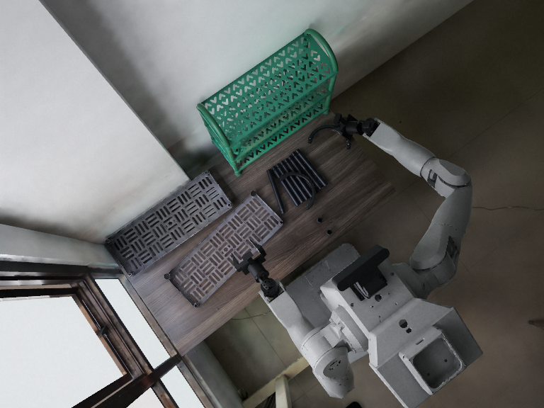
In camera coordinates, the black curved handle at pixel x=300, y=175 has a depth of 2.23 metres.
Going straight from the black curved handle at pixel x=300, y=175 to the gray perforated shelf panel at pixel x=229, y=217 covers 0.37 metres.
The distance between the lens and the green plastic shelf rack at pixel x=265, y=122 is 1.86 metres.
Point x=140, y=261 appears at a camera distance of 2.17 metres.
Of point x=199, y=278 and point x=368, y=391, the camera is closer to point x=199, y=278.
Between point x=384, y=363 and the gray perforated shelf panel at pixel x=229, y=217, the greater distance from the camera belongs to the gray perforated shelf panel at pixel x=229, y=217.
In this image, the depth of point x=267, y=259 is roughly 2.22 metres.
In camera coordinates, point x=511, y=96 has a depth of 3.11 metres.
